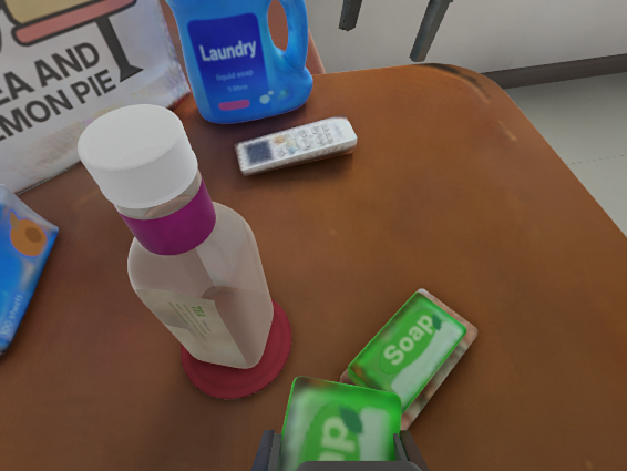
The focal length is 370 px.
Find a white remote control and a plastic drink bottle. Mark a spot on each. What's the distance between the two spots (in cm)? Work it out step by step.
White remote control: pixel (254, 154), depth ~ 41.3 cm
Plastic drink bottle: pixel (209, 248), depth ~ 18.5 cm
Offset across the image ~ 10.1 cm
Depth offset = 41.3 - 18.5 = 22.8 cm
Distance = sqrt(offset across the image**2 + depth offset**2) = sqrt(10.1**2 + 22.8**2) = 24.9 cm
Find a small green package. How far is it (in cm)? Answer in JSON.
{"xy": [396, 364], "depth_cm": 25.4}
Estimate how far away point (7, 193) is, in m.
0.319
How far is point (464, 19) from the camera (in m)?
1.473
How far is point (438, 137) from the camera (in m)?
0.446
